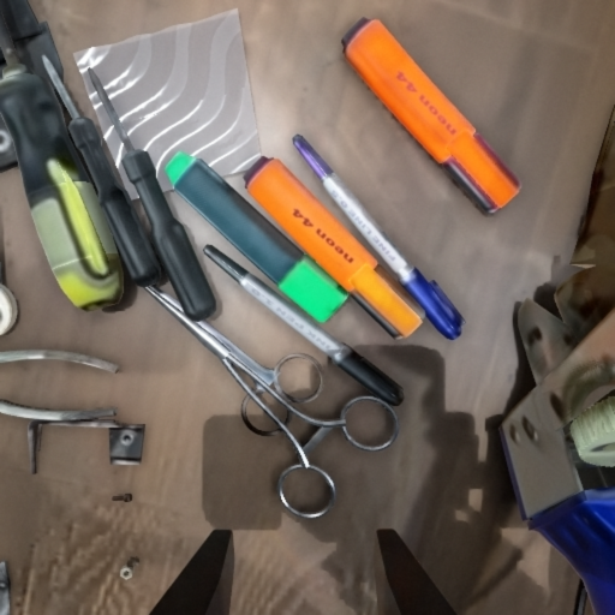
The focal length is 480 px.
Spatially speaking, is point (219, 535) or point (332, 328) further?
point (332, 328)

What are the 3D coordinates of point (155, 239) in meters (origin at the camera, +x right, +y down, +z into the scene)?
(-0.079, -0.035, 0.250)

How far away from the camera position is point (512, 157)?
266 millimetres

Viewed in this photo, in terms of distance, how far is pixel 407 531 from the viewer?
28.8 cm

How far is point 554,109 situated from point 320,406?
0.210 metres

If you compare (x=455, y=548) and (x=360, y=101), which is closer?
(x=360, y=101)

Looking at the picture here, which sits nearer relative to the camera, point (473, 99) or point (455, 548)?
point (473, 99)

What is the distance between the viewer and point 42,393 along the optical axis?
0.275m

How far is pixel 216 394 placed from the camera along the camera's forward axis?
0.277 meters

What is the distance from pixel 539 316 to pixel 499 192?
0.067 m

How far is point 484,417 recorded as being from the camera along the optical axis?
0.281 metres

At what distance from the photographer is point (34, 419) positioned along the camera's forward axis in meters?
0.271

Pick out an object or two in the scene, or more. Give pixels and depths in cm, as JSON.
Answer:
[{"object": "green highlighter", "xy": [315, 297], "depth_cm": 25.6}, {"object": "orange highlighter", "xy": [303, 220], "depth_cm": 25.3}, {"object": "pen", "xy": [377, 237], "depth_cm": 25.9}, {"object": "yellow grip screwdriver", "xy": [63, 202], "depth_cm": 23.3}, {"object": "black screwdriver", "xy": [199, 300], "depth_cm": 25.2}]

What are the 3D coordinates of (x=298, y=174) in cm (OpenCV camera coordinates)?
(-0.5, -7.3, 26.5)

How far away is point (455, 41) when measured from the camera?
25.9cm

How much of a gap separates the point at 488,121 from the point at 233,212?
0.484 feet

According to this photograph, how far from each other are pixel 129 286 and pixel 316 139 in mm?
132

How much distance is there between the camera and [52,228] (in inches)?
9.20
